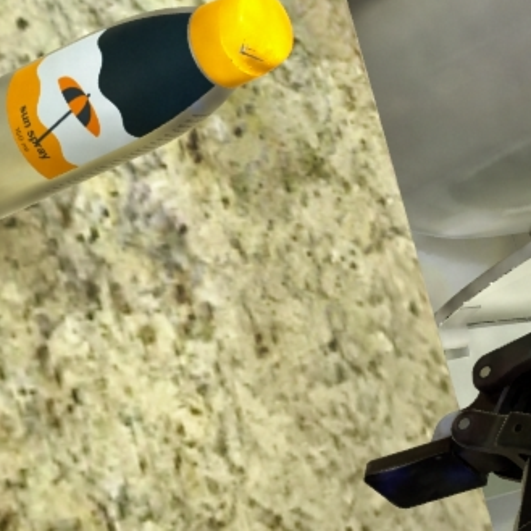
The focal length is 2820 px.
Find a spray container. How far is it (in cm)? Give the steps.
Location: (146, 87)
Edge pixels: (26, 64), (82, 182)
Size in pixels = sqrt((82 - 26)^2 + (182 - 64)^2) = 131 px
Real size: about 5.2 cm
Distance = focal length * real size / size in pixels = 2820 * 5.2 / 131 = 111.9 cm
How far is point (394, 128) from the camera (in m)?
2.050
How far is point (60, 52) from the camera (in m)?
1.107
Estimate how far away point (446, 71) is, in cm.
199.8
